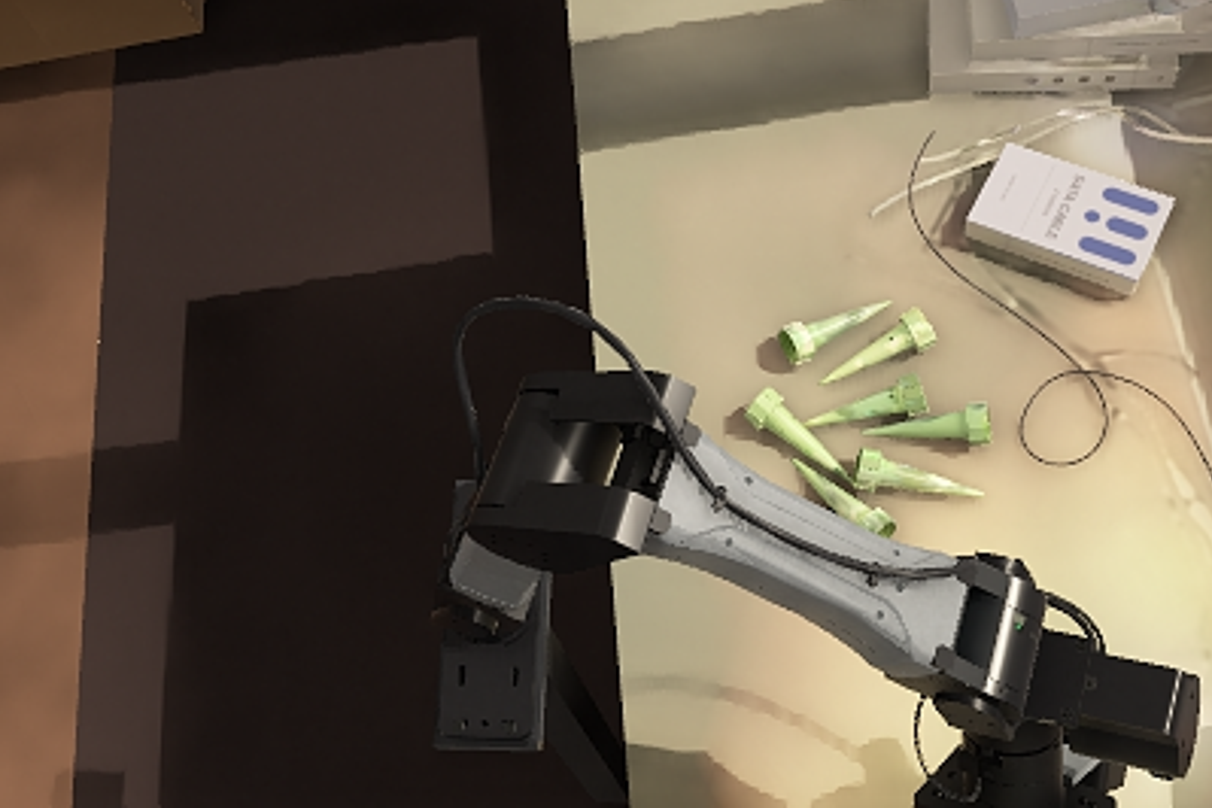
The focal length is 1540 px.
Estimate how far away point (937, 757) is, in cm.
109.2
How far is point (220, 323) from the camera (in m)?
2.227
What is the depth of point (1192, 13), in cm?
126.3
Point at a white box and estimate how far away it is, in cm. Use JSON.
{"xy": [1098, 232], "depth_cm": 122.3}
